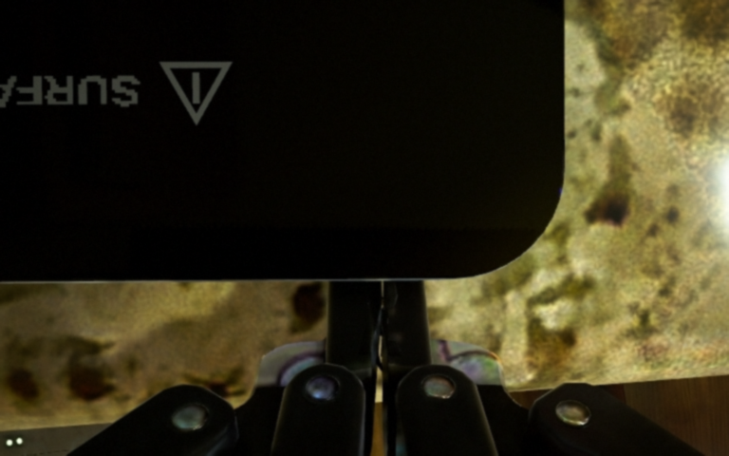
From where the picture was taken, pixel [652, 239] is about 18 cm away.
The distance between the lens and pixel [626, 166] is 18 cm.
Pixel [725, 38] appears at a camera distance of 18 cm.
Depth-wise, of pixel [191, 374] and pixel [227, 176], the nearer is pixel [227, 176].
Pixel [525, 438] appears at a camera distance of 11 cm.
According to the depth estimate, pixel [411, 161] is 12 cm from the camera.
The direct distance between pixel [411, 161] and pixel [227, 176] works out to 3 cm.
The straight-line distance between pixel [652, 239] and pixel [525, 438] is 8 cm.
